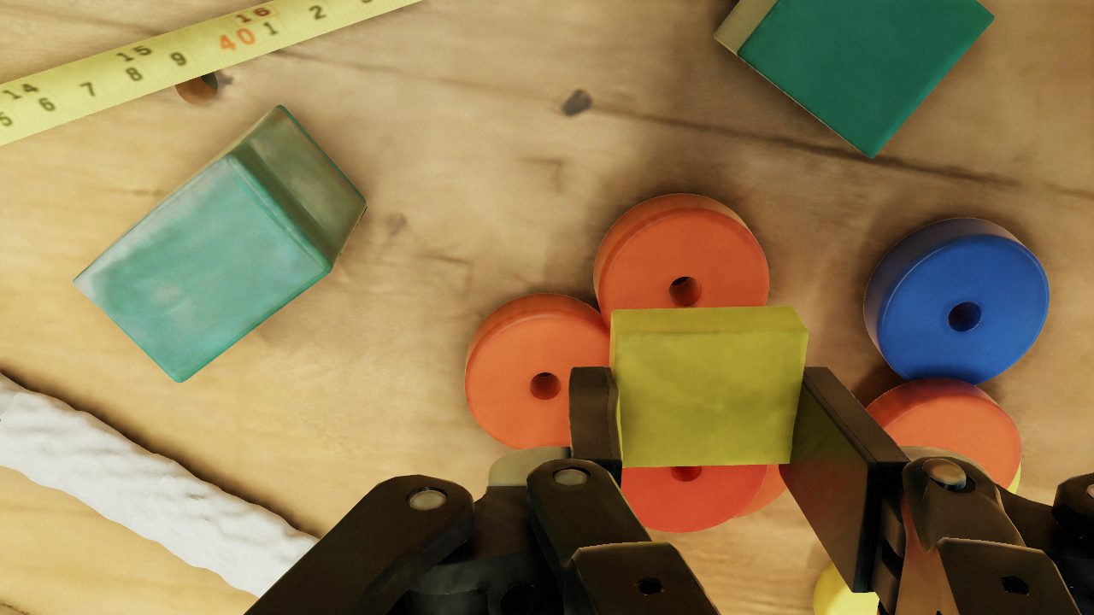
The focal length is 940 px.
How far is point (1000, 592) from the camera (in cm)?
9.4
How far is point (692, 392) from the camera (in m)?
0.158
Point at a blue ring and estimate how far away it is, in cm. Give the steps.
Pixel: (929, 313)
Edges: (891, 367), (1018, 240)
Size in pixels = √((1018 - 891)² + (367 - 240)²) = 180 px
Physical size ≈ 3.7 cm
Depth = focal length · physical size / size in pixels = 940 · 3.7 / 180 = 19.3 cm
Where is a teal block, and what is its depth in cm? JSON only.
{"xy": [286, 234], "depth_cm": 16.6}
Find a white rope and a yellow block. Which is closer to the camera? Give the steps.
White rope: pixel (184, 518), depth ≈ 21.7 cm
Yellow block: pixel (722, 390), depth ≈ 15.8 cm
Comparison: 15.8 < 21.7
Closer to the camera: yellow block
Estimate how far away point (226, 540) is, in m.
0.220
